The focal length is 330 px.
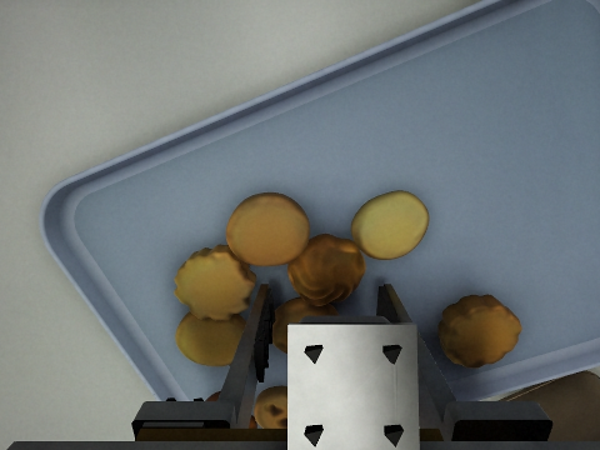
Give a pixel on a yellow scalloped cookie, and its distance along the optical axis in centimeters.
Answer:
(226,278), 18.1 centimeters

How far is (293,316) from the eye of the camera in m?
0.195

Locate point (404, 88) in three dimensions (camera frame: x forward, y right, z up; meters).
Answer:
(0.160, 0.051, 0.066)

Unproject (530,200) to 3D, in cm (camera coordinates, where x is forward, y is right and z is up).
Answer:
(17.7, 12.5, 1.3)

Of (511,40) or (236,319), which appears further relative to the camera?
(236,319)

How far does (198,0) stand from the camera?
0.154 metres

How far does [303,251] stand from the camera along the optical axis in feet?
0.592

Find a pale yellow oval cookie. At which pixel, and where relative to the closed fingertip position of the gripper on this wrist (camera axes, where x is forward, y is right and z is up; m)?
(373,234), offset (0.001, 0.026, 0.036)

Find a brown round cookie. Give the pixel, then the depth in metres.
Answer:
(273, 228), 0.174 metres

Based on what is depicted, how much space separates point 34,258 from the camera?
201 mm

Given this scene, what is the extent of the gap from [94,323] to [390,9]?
0.245 m

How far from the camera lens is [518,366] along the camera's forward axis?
214mm

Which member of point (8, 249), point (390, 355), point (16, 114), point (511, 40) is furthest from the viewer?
point (8, 249)

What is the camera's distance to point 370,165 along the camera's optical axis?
0.173 meters

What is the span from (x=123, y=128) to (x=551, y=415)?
0.999 feet

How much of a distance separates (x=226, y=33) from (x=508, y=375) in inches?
10.26

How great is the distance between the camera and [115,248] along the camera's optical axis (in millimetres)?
192

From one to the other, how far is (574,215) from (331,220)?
0.134 meters

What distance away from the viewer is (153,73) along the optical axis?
165 mm

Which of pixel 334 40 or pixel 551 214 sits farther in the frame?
pixel 551 214

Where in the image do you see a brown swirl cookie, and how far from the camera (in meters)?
[328,281], 0.180 meters
